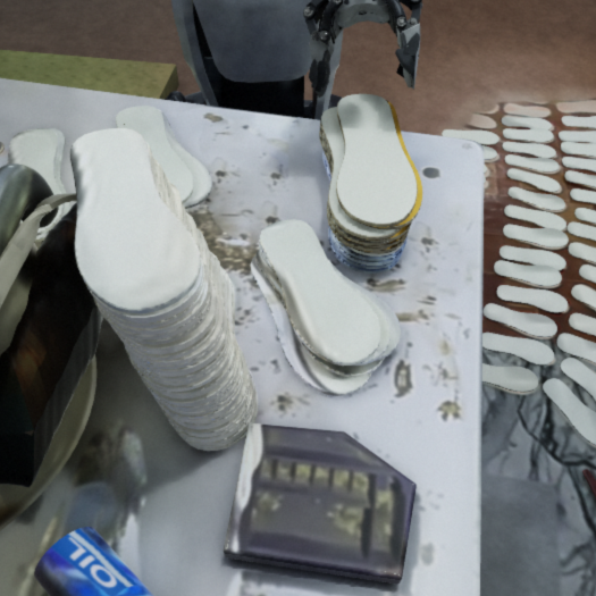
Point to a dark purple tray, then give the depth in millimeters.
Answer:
(329, 475), 461 millimeters

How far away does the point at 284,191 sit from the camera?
683 millimetres

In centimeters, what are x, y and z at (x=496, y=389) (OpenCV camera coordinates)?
(46.6, 21.6, 146.0)

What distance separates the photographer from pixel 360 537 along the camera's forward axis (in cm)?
43.2

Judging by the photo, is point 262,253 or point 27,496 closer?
point 27,496

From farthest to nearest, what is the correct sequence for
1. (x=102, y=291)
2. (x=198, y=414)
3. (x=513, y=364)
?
(x=513, y=364) > (x=198, y=414) > (x=102, y=291)

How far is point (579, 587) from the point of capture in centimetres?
116.2

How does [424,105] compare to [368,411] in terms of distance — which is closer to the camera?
[368,411]

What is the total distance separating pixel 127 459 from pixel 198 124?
16.55 inches

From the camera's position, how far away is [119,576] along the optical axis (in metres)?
0.392

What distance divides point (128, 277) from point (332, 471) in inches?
8.20

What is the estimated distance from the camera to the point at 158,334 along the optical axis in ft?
1.228

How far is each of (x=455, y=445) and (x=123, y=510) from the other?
0.853ft

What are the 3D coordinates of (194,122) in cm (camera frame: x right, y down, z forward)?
(-11.9, -20.2, 75.6)

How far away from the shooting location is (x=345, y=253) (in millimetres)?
602

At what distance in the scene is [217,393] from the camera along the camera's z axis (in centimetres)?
43.7

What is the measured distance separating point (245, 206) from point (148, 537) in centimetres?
35.0

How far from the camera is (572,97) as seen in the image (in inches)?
88.79
